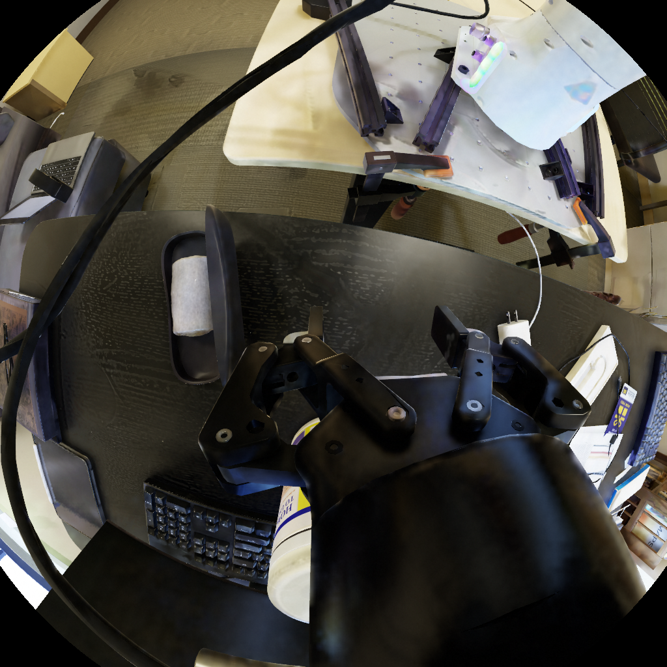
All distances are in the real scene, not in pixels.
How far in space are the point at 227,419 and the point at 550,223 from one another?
0.434 metres

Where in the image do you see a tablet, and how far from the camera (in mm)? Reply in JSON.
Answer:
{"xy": [83, 503], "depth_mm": 317}

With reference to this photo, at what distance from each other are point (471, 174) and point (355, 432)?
327 mm

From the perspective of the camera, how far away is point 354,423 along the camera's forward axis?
81 millimetres

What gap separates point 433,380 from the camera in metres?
0.099

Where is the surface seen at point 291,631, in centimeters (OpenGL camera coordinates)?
(-5.3, -37.7, -20.6)

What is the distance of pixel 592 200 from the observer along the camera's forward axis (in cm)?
25.8

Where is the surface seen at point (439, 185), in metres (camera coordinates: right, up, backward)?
(0.124, 0.172, -0.279)

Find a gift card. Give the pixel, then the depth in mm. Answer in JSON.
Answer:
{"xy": [624, 401], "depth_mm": 353}

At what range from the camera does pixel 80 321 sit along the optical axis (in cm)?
29.5

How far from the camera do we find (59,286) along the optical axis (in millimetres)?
61

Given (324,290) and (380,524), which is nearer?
(380,524)

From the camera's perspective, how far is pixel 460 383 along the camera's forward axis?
8.7 centimetres

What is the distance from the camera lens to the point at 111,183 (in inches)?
25.48

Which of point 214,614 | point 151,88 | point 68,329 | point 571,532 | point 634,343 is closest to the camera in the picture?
point 571,532

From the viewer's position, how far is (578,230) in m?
0.289

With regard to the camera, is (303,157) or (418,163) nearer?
(418,163)

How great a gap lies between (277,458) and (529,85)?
35.8cm

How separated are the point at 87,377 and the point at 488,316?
0.577 m
